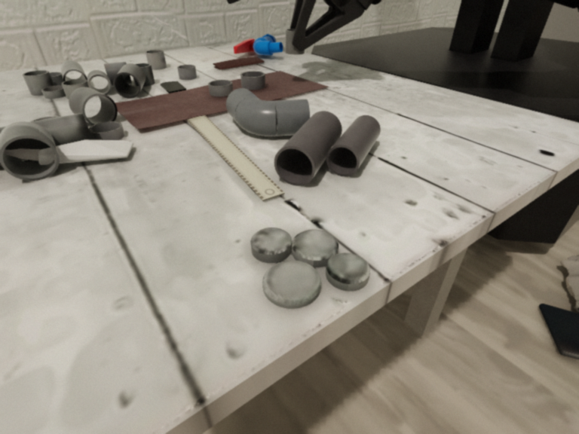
Find the distance between the large brown sheet @ column 194, row 99 and the camera. In cm, please.
~38cm

Find the distance between the grey pipe elbow @ column 295, row 115 and the camera. In cm, please.
~28cm

Find the distance between pixel column 352, row 52 and the camera. In cm, please.
~75cm

Find the distance between pixel column 26, row 333 and the camera. In cm, please.
~14cm

Find the distance between pixel column 346, row 93 and the camera. In cm, please.
~40cm

